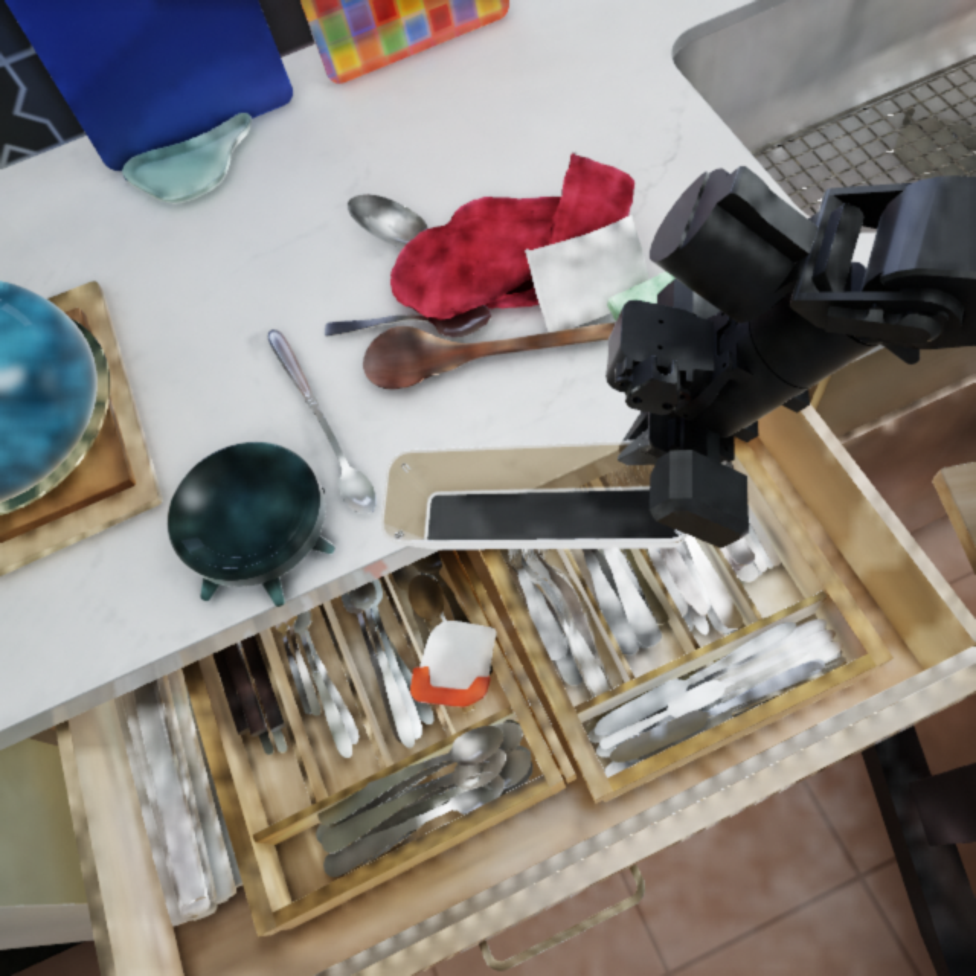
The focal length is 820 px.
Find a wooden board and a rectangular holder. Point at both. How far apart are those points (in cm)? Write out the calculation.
Wooden board: at (142, 490), depth ≈ 72.8 cm
Rectangular holder: at (452, 493), depth ≈ 68.2 cm
Offset in the image plane ≈ 27.5 cm
Depth offset = 72.8 − 68.2 = 4.6 cm
Straight-line distance = √(offset in the image plane² + depth offset²) = √(27.5² + 4.6²) = 27.9 cm
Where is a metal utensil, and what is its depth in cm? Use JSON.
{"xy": [357, 490], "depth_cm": 71.2}
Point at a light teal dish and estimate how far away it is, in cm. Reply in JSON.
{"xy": [174, 177], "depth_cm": 90.6}
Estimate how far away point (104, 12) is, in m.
0.822
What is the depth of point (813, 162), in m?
1.105
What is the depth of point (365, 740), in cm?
82.0
